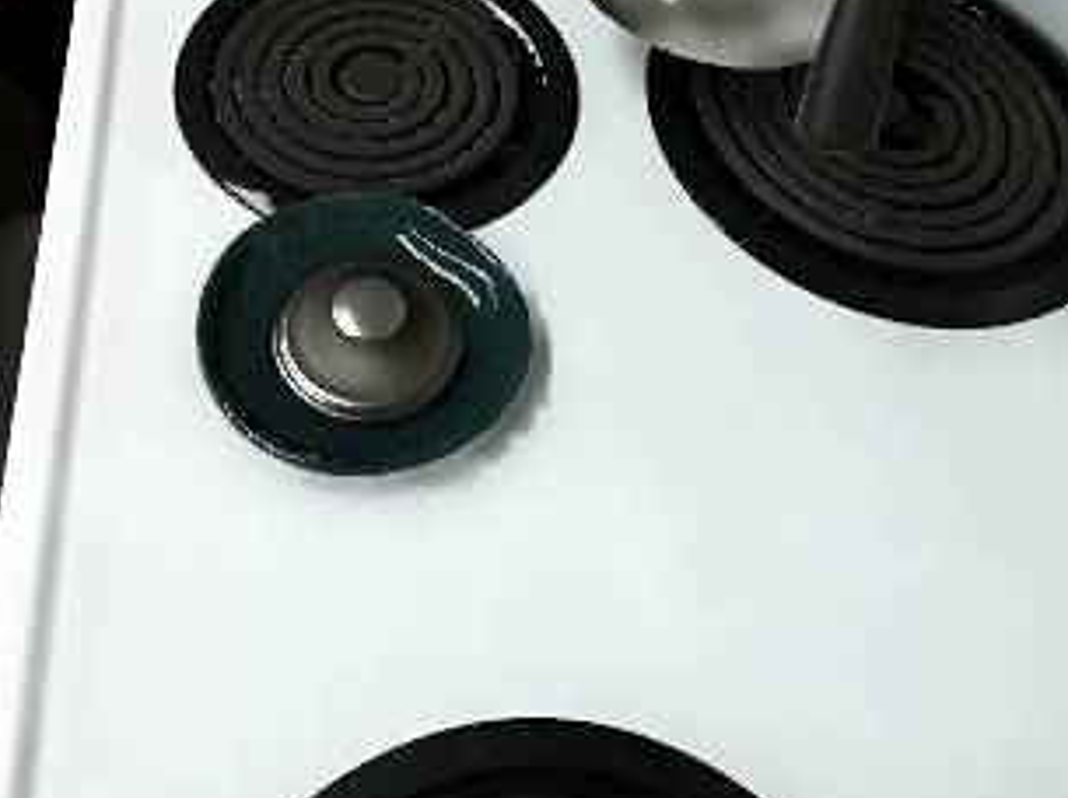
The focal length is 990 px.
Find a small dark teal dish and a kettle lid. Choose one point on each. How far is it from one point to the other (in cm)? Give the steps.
Small dark teal dish: at (292, 435), depth ≈ 37.2 cm
Kettle lid: at (344, 337), depth ≈ 38.8 cm
Offset in the image plane ≈ 4.0 cm
Depth offset = 38.8 − 37.2 = 1.6 cm
Straight-line distance = √(offset in the image plane² + depth offset²) = √(4.0² + 1.6²) = 4.3 cm
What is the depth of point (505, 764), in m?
0.325
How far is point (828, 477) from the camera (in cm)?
39.5
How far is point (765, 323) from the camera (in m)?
0.429
